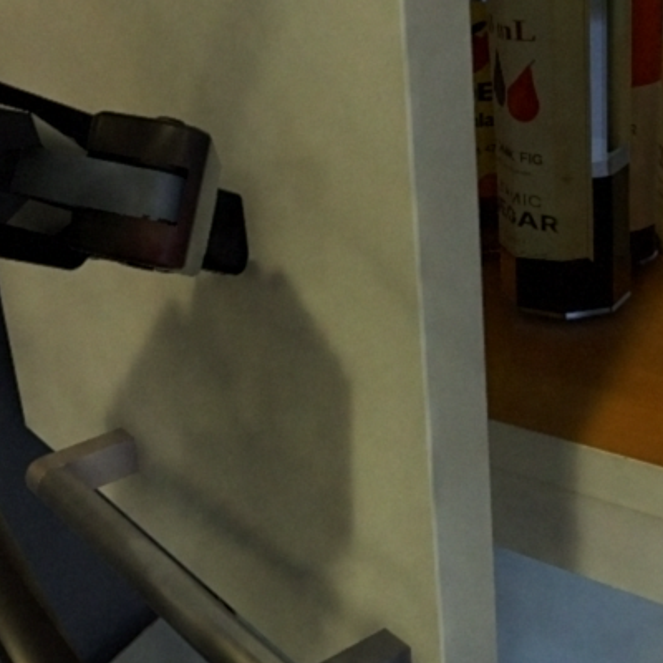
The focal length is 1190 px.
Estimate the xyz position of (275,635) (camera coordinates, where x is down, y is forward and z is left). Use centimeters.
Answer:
(9.6, 38.3, 1.8)

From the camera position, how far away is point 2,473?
1.825ft

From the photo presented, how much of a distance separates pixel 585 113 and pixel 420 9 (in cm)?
21.4

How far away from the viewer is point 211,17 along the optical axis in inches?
11.92

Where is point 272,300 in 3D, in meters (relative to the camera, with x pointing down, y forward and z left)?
(-0.008, 0.320, 0.016)

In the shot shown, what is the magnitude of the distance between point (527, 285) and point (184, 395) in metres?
0.159

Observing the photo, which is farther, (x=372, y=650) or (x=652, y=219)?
(x=652, y=219)

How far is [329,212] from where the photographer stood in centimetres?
28.4

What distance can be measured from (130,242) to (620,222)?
0.294m

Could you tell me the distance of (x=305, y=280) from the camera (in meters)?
0.303

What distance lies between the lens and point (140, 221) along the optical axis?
219 mm

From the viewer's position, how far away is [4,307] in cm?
52.2

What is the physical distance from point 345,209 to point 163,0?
90 mm

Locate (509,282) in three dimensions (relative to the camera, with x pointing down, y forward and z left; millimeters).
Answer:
(-20, 488, -73)

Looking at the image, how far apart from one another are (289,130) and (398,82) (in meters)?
0.047

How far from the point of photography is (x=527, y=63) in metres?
0.439

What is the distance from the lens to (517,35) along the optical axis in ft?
1.432

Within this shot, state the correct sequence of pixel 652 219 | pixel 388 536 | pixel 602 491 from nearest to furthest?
pixel 388 536 < pixel 602 491 < pixel 652 219

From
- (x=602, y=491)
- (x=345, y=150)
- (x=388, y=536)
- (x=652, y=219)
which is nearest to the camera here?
(x=345, y=150)

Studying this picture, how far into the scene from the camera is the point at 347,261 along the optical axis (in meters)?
0.284

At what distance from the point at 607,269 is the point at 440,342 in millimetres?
215

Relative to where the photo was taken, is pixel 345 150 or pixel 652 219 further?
pixel 652 219
